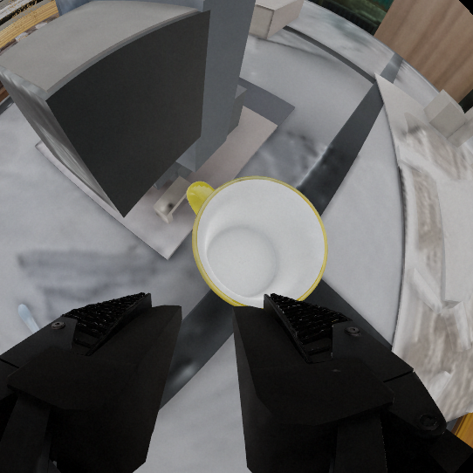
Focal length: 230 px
By how much should the gripper move forward to bring its tips level with point (435,261)?
Answer: approx. 0.145 metres
Operator question: how far should I jog the arm left/right and up/down to center on the white mug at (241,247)?
Answer: 0.030 metres right / 0.018 metres up
relative position of point (279,249) wrt fingertips in gripper coords
Answer: 0.070 metres right / 0.017 metres up / 0.127 metres forward
What's the left-right separation from the fingertips to the white terrain model at (460,257)?
Answer: 0.413 metres right
Need to align with point (448,339): what's my horizontal and vertical correction?
Answer: 0.379 metres right / 0.138 metres down
Side of point (435,261) with respect to the end effector: left or right?
Answer: right
How much more must the gripper move forward for its fingers to be level with the white mug?
Answer: approx. 0.135 metres
